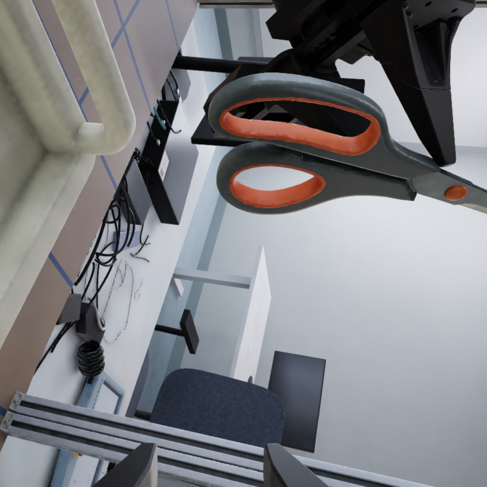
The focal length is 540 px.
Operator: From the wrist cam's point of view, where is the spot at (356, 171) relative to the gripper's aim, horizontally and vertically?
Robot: 6.7 cm right and 5.4 cm up.
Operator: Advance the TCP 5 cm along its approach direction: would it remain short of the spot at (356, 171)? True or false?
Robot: True.
